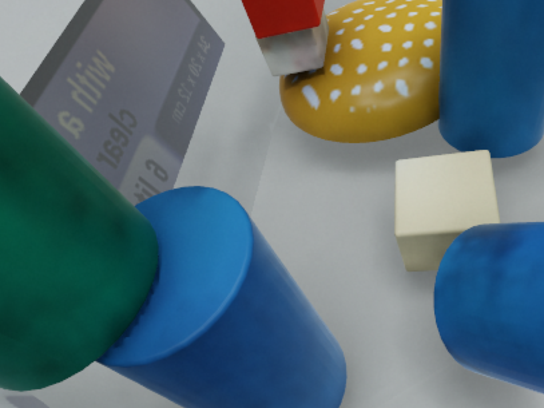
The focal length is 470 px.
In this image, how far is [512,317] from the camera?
2.63 inches

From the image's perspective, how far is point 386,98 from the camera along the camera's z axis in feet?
0.406

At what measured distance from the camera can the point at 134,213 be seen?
6.8 centimetres

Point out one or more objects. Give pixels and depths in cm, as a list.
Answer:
- blue cylinder [221,323]: 6.1 cm

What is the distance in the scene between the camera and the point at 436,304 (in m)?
0.082

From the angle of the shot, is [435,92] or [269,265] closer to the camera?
[269,265]

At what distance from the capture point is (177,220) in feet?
0.240

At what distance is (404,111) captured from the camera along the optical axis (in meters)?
0.123

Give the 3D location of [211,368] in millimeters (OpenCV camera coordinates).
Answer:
(-8, 22, 65)

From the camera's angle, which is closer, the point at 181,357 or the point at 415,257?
the point at 181,357

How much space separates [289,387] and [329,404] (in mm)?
19

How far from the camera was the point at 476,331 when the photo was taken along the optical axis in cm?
7.4

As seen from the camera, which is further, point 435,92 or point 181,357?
point 435,92

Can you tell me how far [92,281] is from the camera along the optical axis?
0.189ft

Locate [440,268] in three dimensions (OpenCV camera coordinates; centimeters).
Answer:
(3.1, 1.2, 8.3)

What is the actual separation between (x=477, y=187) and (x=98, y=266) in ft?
0.252

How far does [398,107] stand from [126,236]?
0.085m
